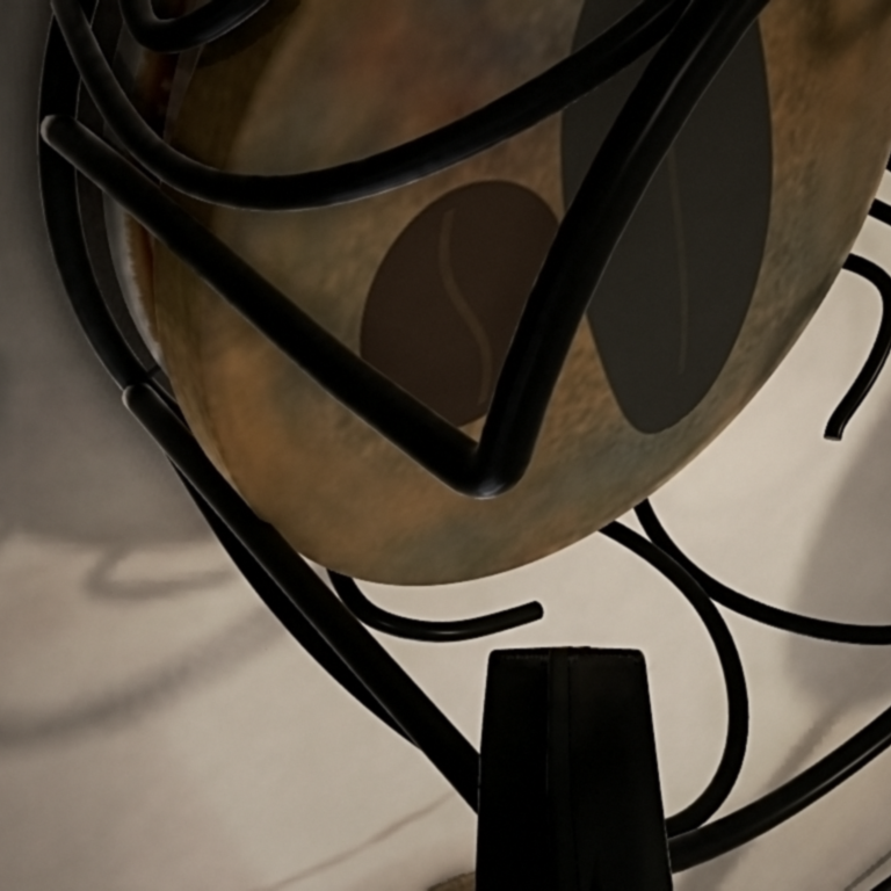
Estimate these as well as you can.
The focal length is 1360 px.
State the distance between the gripper fingertips and the wire coaster basket near (390, 690).
I estimate 2.8 centimetres.
For alignment with the surface at (160, 109), would you move the gripper left or right?
For the surface at (160, 109), it's left.
sideways offset the surface at (768, 118) vs gripper
Around 2.6 centimetres right.
If the end effector travels 10 centimetres straight along where it's pointed, does it stop short of the surface at (160, 109)? (yes/no)
No.
How far in front of the tool tip does the surface at (768, 118) sit along the gripper's axis, ignoring sideways offset?
Close to 8.0 centimetres.
